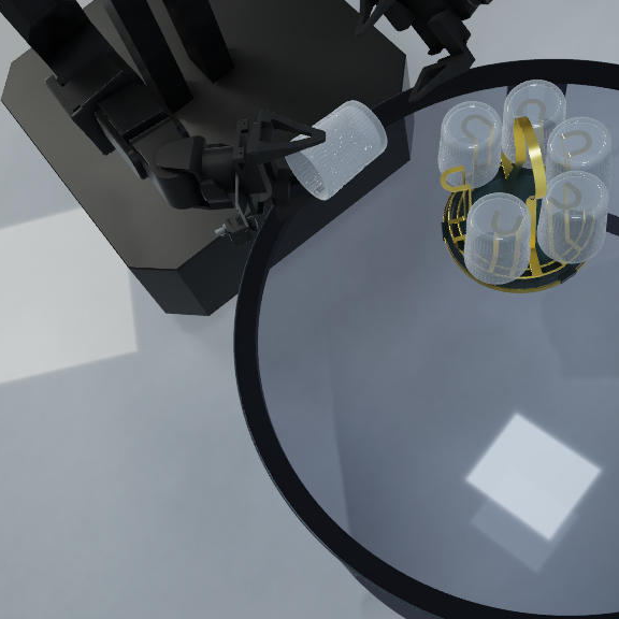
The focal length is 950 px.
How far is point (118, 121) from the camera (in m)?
1.192
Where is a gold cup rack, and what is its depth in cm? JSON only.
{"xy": [519, 126], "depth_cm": 113.0}
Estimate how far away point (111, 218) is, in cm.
166.9
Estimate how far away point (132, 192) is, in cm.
167.8
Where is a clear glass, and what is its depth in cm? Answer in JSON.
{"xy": [326, 172], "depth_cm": 105.0}
